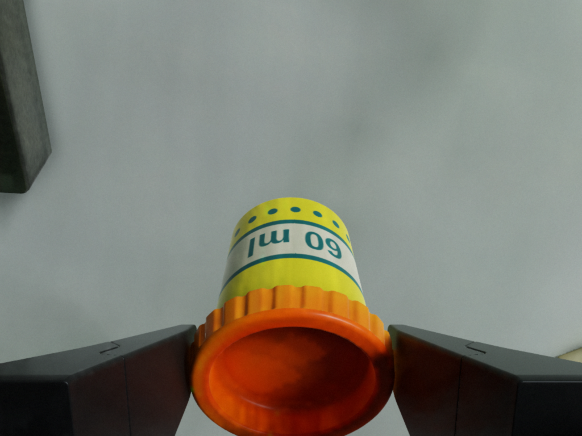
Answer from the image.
The point at column 544, row 91 is at a depth of 0.248 meters.
The point at column 574, row 419 is at a depth of 0.091 meters.
The point at column 580, row 319 is at a depth of 0.326 meters.
The point at column 346, row 112 is at a depth of 0.253 meters.
The point at column 264, row 171 is at a depth of 0.269 meters.
The point at column 34, row 93 is at a depth of 0.239 meters.
The range from the camera to the point at column 467, row 157 is 0.266 meters.
The distance from the point at column 467, row 157 to the point at column 574, row 419 is 0.188 meters.
